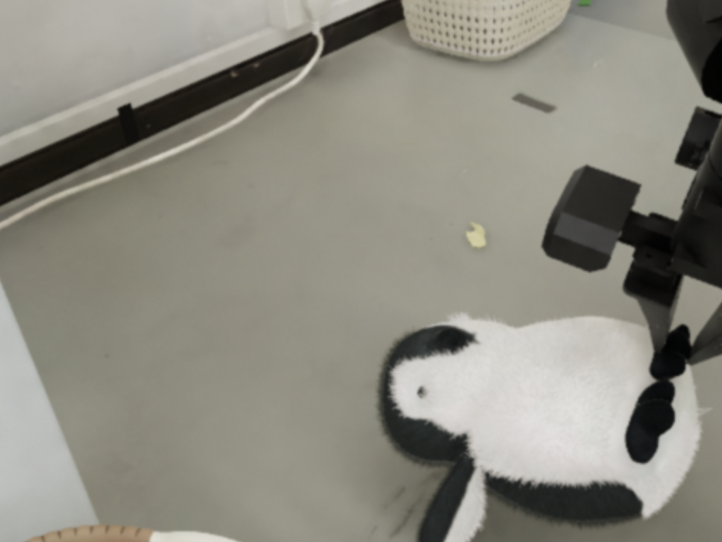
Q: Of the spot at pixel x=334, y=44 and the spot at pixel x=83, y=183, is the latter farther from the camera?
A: No
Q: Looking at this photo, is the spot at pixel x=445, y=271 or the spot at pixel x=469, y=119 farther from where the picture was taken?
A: spot at pixel x=469, y=119
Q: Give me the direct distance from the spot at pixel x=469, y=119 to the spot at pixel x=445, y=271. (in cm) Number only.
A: 33.1
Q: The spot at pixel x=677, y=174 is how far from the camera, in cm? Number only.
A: 98.4
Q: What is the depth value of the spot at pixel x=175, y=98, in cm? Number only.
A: 112.2
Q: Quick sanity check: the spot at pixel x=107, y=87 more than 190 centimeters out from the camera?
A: No
